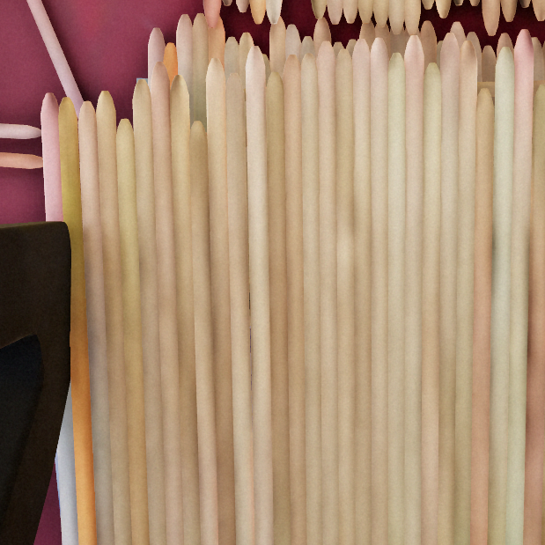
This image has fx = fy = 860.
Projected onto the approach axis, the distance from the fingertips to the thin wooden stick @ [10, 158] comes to 1.3 cm.
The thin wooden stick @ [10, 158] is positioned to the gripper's left.
